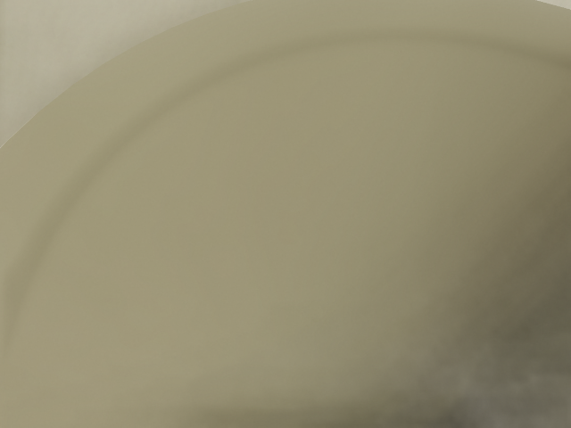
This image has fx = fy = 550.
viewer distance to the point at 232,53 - 4.0 centimeters.
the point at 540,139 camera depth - 3.6 centimeters.
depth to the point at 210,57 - 3.9 centimeters.
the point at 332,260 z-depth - 3.1 centimeters.
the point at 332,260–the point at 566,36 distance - 2.6 centimeters.
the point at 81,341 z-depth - 2.9 centimeters.
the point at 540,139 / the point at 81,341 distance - 3.0 centimeters.
